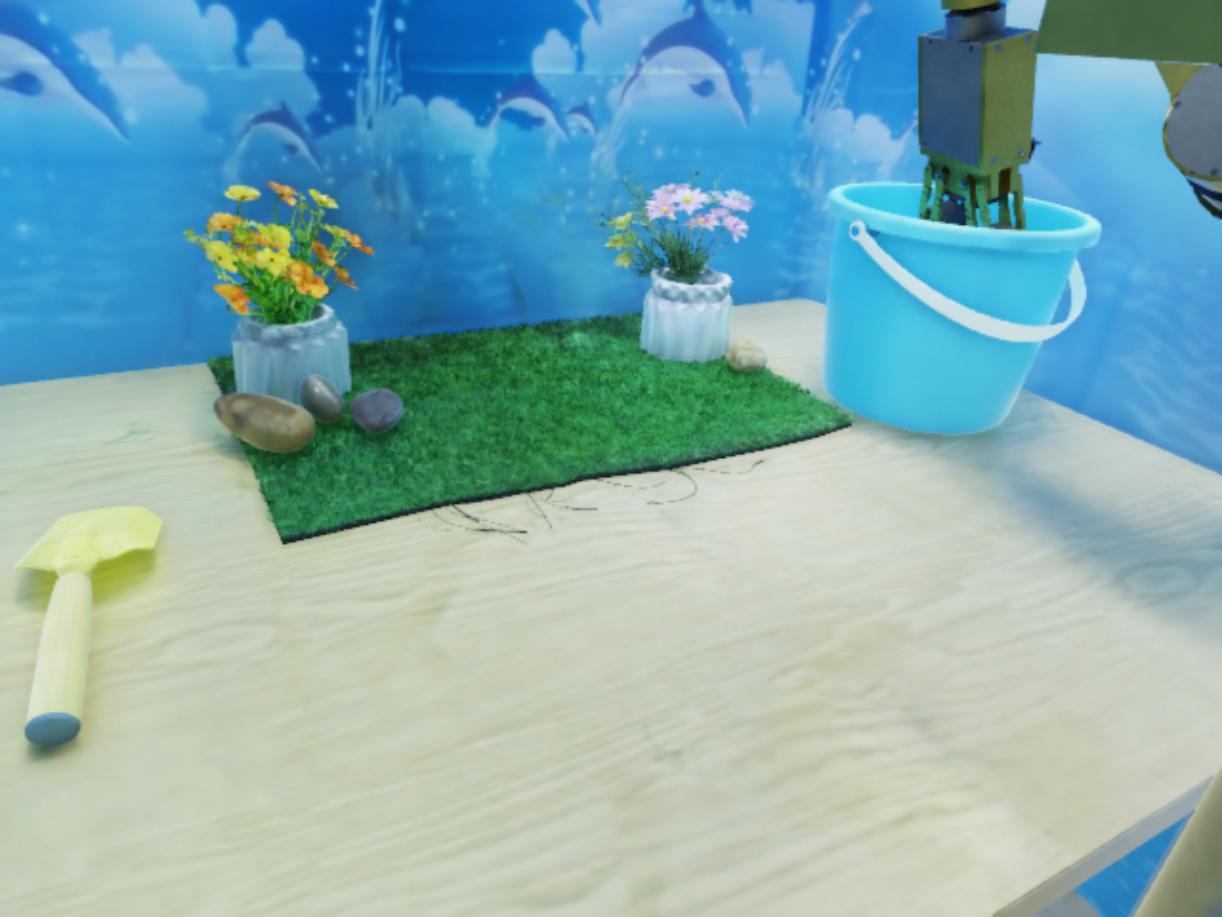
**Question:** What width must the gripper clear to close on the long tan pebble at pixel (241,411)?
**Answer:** 1.6 in

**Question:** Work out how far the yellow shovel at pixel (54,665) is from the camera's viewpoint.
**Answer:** 14.5 in

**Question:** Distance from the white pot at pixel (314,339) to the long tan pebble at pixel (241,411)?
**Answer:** 3.8 in

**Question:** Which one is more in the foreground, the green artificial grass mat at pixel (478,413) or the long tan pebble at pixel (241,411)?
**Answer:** the long tan pebble

